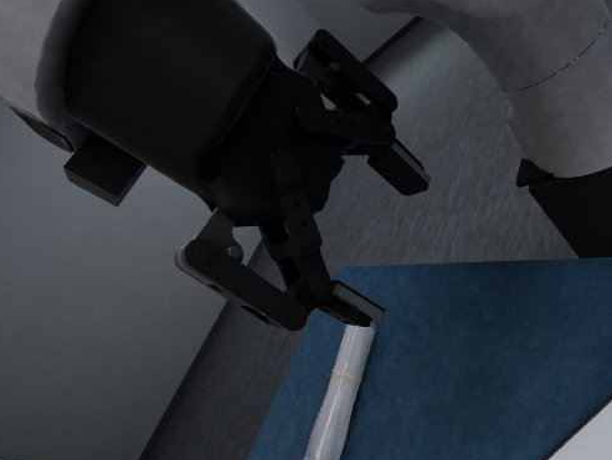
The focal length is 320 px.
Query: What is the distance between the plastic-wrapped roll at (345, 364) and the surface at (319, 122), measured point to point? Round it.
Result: Around 42 cm
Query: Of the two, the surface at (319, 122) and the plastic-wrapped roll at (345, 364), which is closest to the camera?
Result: The surface at (319, 122)
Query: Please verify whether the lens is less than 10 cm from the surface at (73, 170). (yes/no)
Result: No
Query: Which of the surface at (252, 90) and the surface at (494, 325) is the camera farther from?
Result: The surface at (494, 325)
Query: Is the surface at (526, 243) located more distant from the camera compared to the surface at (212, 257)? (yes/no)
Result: Yes
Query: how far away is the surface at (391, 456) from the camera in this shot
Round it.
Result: Around 38 cm
